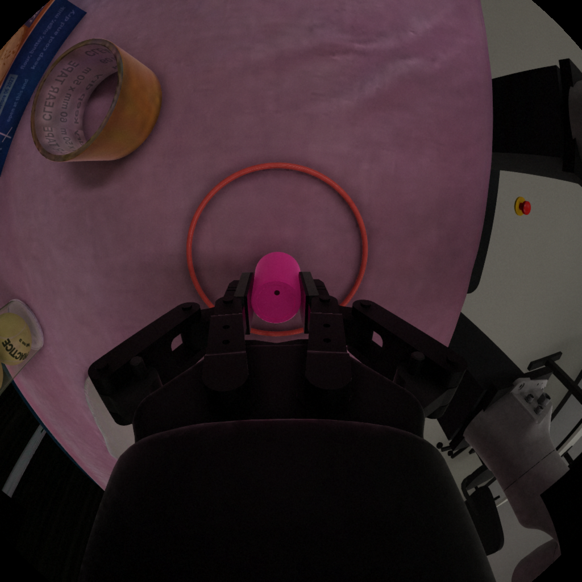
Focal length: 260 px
Could you estimate how far the pink cup at <274, 297> is from the camera? Use centimetres. Roughly is fine. Spell it out.
Answer: fourteen centimetres
Is it the case that the spot at pixel <229, 110> is closer to the camera than the spot at pixel <356, 374>? Return a boolean.
Answer: false
Give me the depth of the spot at pixel <329, 235>. Use centimetres. Roughly is fine. Spell it out.
Answer: twenty centimetres
Can you tell how far the spot at pixel <98, 136> is from the camera? Use centimetres. Roughly is fine. Spell it out.
Answer: ten centimetres
How far away from the viewer does the spot at pixel <98, 282> sit? Use centimetres. Roughly is fine. Spell it out.
Answer: twenty centimetres
